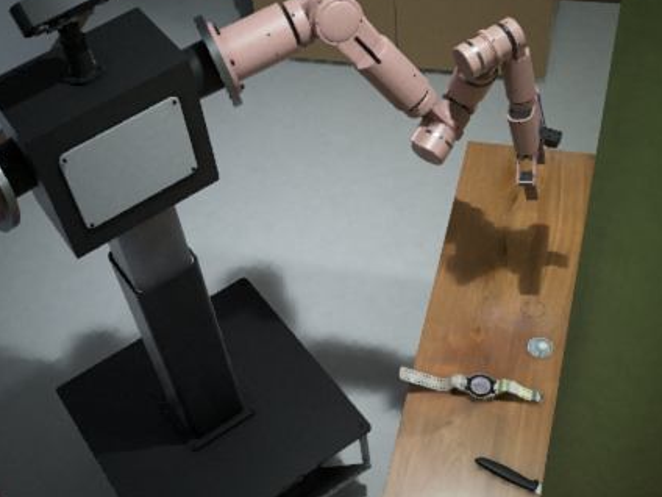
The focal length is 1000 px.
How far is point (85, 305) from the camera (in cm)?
304.5
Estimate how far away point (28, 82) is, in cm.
158.4
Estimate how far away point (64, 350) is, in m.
2.95
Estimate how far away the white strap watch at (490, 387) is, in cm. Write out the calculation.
Actual span ≈ 24.4 cm
Edges: (404, 380), (539, 391)
Apparent span = √((539 - 404)² + (391 - 380)²) = 135 px
Distance from the camera = focal length · actual span / apparent span = 1000 · 24.4 / 135 = 180.7 cm
